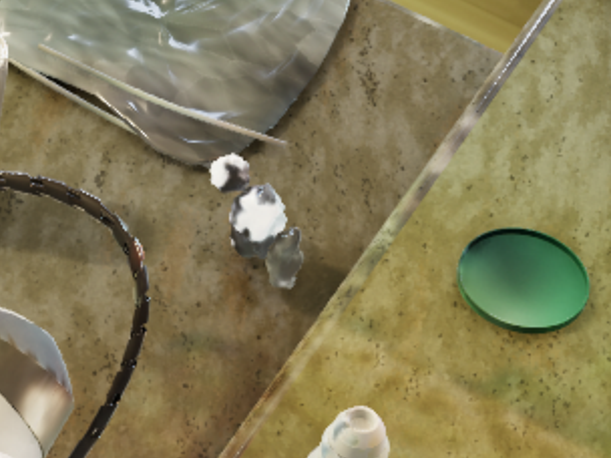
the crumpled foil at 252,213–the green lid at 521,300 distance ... 24 centimetres.
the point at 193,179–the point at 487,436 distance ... 42 centimetres.
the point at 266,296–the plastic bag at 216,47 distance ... 22 centimetres.
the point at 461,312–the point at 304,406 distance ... 14 centimetres.
